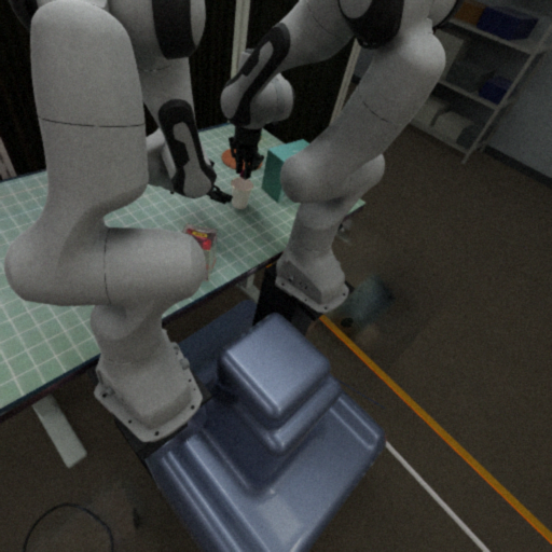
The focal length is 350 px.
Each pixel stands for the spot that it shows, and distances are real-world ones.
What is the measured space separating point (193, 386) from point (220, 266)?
1.188ft

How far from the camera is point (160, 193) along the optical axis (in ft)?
3.76

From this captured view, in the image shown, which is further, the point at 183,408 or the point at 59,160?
the point at 183,408

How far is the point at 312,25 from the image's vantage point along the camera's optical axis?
0.61 m

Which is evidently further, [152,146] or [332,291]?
[332,291]

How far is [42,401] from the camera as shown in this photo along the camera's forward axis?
1228 mm

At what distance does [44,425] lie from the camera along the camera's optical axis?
127.4cm

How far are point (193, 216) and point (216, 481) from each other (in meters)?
0.77

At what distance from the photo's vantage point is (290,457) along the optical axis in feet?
3.31

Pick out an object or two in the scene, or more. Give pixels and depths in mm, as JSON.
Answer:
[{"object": "white paper cup", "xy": [242, 194], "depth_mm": 1114}]

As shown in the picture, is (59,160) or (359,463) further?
(359,463)

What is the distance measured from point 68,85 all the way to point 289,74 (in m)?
1.57

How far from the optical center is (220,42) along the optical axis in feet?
5.08

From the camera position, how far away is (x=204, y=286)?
93.5cm

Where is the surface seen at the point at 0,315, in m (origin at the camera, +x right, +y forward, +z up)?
(-0.615, 0.781, -0.088)

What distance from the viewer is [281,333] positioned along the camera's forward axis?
84.7 cm

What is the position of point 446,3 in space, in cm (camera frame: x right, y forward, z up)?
(24.9, 51.0, 39.7)

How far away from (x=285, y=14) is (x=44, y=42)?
1488 millimetres
